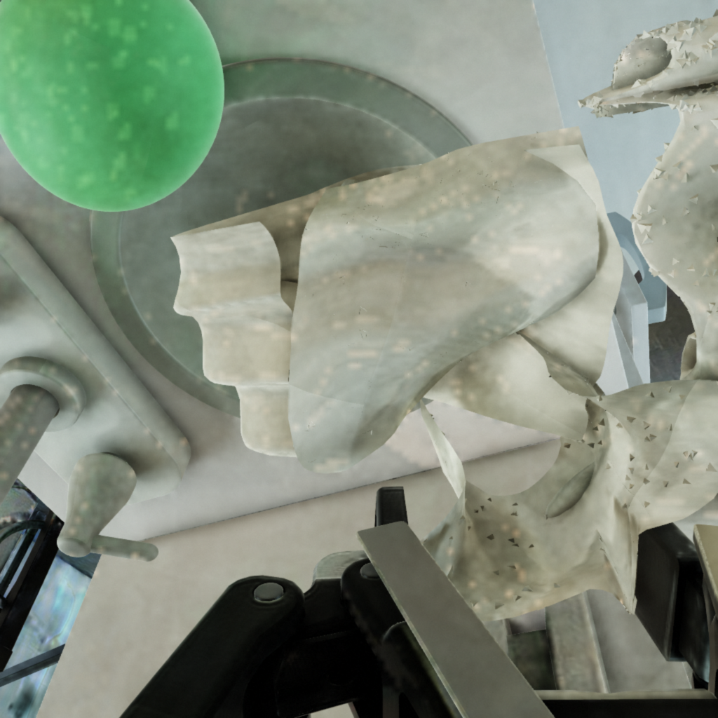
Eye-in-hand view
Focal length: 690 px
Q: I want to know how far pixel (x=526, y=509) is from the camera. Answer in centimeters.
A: Estimated at 18.7 centimeters.
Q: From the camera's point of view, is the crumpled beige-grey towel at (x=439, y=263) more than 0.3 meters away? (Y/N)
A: N.
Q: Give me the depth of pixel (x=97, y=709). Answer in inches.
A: Pixel (x=97, y=709) sits about 12.2 inches away.
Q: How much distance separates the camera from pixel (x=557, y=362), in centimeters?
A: I'd estimate 15.7 centimeters.
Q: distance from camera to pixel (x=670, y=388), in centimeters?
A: The depth is 13.5 centimeters.
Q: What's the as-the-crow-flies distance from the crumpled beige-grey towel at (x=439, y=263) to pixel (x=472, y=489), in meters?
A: Roughly 0.070 meters in a straight line.
